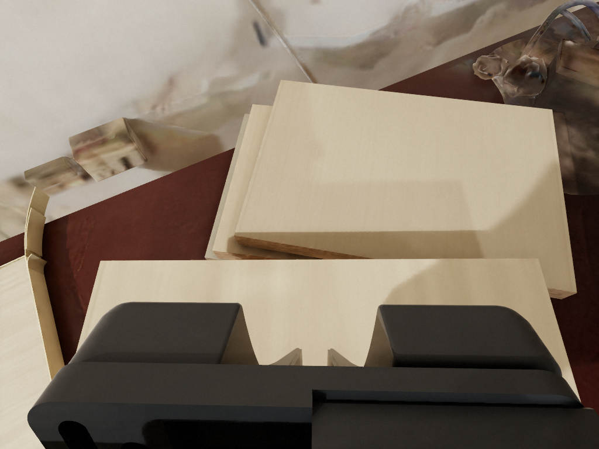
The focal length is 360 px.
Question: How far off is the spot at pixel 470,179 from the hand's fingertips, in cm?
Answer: roughly 23.7 cm

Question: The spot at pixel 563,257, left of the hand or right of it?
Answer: right

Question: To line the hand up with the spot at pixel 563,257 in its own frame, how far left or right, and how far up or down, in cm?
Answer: right 19.5 cm, down 3.6 cm

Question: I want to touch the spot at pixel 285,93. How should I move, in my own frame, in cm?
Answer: left 3.3 cm, up 5.9 cm, forward 28.1 cm

